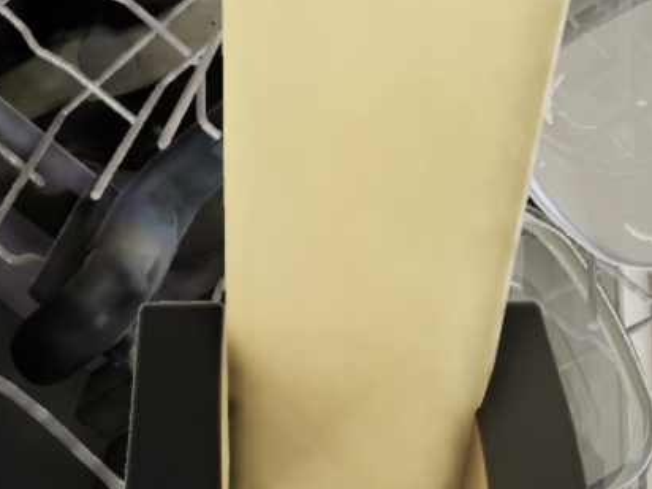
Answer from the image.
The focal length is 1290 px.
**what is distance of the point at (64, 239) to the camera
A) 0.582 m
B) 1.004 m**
A

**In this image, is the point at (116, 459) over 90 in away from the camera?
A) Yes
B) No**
B

